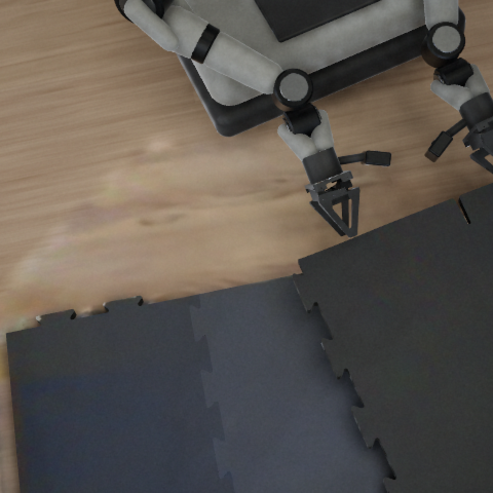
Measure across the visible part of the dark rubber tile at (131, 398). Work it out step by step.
Physical span: about 31.8 cm
Edge pixels: (12, 409), (204, 392)
Apparent span = sqrt((204 - 12)^2 + (409 - 392)^2) = 193 px
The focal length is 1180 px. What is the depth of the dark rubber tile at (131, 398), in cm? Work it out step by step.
Distance = focal length * physical span / apparent span = 1180 * 31.8 / 193 = 194.4 cm
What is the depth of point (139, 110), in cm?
221.0
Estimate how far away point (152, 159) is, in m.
2.151
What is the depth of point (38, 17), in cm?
235.6
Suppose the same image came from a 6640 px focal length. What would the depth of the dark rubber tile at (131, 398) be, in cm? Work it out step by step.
Distance = focal length * physical span / apparent span = 6640 * 31.8 / 193 = 1094.1 cm
